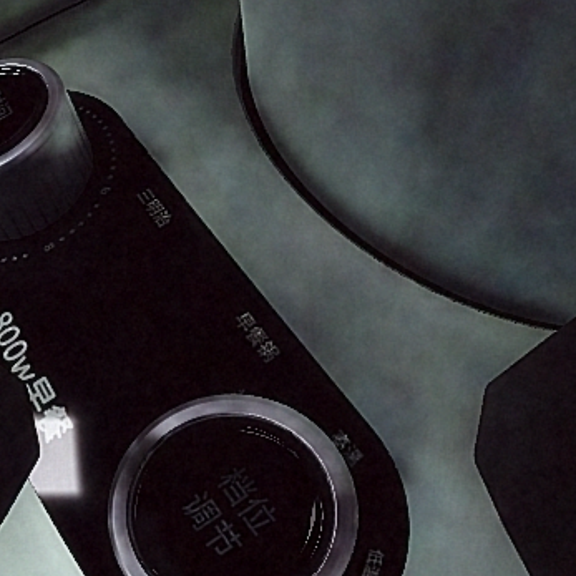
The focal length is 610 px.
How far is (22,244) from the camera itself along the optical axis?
0.371 ft

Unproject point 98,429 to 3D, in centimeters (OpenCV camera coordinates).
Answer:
(-3.1, 2.4, 9.7)

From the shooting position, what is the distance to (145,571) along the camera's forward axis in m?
0.07

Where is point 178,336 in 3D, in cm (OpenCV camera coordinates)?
(-1.9, 0.8, 10.4)

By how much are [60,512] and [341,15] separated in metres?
0.09

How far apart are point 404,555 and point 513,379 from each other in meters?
0.04

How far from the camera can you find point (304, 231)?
0.376 feet

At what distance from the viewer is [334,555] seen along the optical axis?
7.1 cm

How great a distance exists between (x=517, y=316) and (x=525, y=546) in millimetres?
64

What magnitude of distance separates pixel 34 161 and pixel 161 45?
0.06 metres

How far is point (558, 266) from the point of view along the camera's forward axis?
0.300 feet

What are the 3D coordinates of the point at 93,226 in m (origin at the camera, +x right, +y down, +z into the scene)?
(-0.038, -0.012, 0.115)

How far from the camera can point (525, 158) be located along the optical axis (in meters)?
0.07

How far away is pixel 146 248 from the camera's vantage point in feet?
0.37

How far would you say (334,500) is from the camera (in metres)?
0.07

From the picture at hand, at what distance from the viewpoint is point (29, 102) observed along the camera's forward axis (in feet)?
0.34
